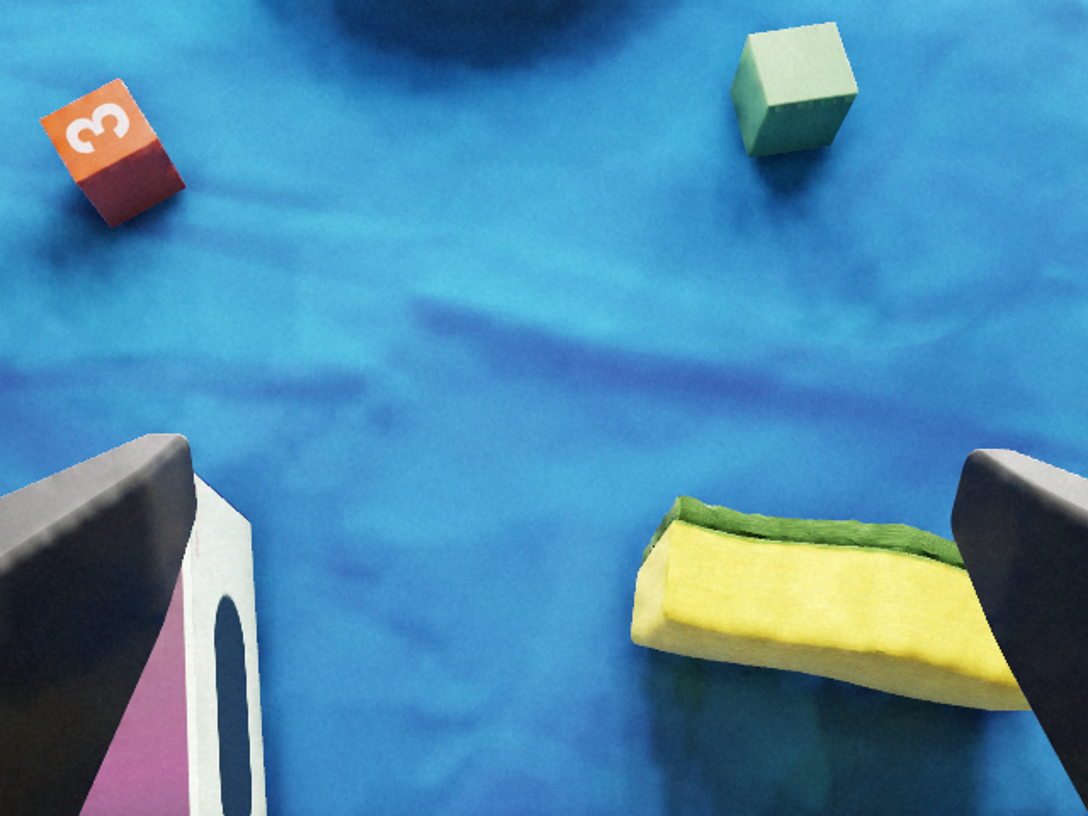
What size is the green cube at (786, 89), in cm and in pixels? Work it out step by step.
Real size ≈ 4.4 cm
Opposite edges: (731, 98), (855, 80)
Apparent size = √((855 - 731)² + (98 - 80)²) = 125 px
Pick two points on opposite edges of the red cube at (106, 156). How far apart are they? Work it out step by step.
Real size ≈ 2.9 cm
Opposite edges: (73, 176), (152, 130)
Apparent size = √((152 - 73)² + (176 - 130)²) = 91 px
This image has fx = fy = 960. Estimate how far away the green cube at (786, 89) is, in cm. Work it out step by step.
Distance = focal length · real size / apparent size = 960 · 4.4 / 125 = 33.8 cm
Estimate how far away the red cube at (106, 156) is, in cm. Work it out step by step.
Distance = focal length · real size / apparent size = 960 · 2.9 / 91 = 30.6 cm
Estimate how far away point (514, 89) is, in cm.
35.1
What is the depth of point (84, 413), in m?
0.312
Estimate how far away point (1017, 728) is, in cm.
27.4
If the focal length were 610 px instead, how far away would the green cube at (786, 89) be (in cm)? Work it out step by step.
Distance = focal length · real size / apparent size = 610 · 4.4 / 125 = 21.5 cm
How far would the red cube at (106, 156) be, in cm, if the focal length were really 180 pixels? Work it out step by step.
Distance = focal length · real size / apparent size = 180 · 2.9 / 91 = 5.7 cm
